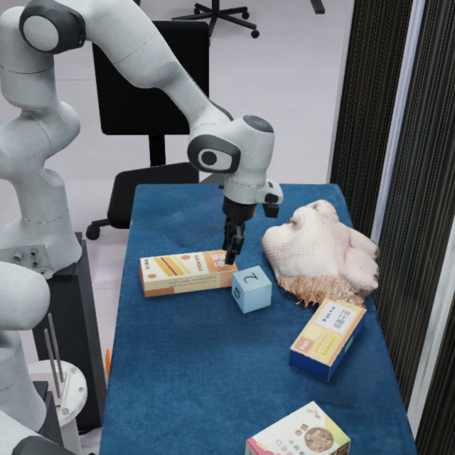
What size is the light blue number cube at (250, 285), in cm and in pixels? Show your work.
Actual size ≈ 9.7 cm
Opposite edges: (245, 269), (258, 309)
Size in the image = √((258 - 245)² + (309 - 269)²) = 42 px
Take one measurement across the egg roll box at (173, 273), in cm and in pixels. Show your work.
Actual size ≈ 22.9 cm
Opposite edges: (140, 278), (235, 266)
Size in the image = √((235 - 140)² + (278 - 266)²) = 96 px
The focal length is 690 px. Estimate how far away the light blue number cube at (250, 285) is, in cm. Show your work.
Depth = focal length × actual size / size in the image = 690 × 9.7 / 42 = 159.4 cm
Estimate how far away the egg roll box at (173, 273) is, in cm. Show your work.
Depth = focal length × actual size / size in the image = 690 × 22.9 / 96 = 164.6 cm
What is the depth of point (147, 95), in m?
2.452
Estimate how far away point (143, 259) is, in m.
1.659
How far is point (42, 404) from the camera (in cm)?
134.2
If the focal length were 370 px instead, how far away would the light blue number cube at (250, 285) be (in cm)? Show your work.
Depth = focal length × actual size / size in the image = 370 × 9.7 / 42 = 85.5 cm
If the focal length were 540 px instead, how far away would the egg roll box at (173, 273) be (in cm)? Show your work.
Depth = focal length × actual size / size in the image = 540 × 22.9 / 96 = 128.8 cm
